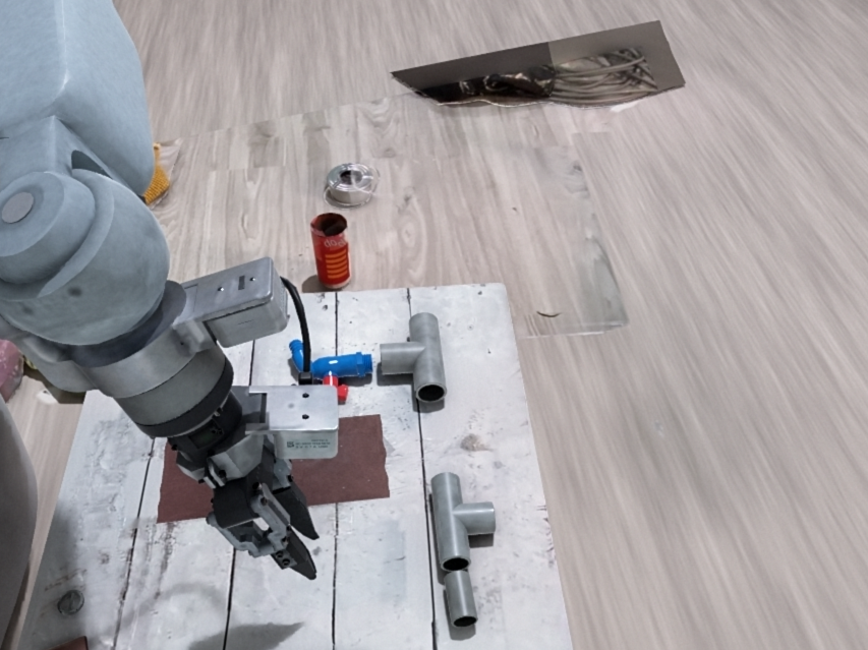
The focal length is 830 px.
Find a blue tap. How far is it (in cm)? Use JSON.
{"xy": [356, 365], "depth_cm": 84.8}
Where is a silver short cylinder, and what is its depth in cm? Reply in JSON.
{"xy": [351, 179], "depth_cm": 150.1}
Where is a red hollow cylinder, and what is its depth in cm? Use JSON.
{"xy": [330, 247], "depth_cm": 126.8}
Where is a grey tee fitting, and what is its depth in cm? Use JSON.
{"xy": [414, 351], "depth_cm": 84.7}
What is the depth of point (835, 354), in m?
1.212
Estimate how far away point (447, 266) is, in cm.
136.7
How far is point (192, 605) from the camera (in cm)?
69.0
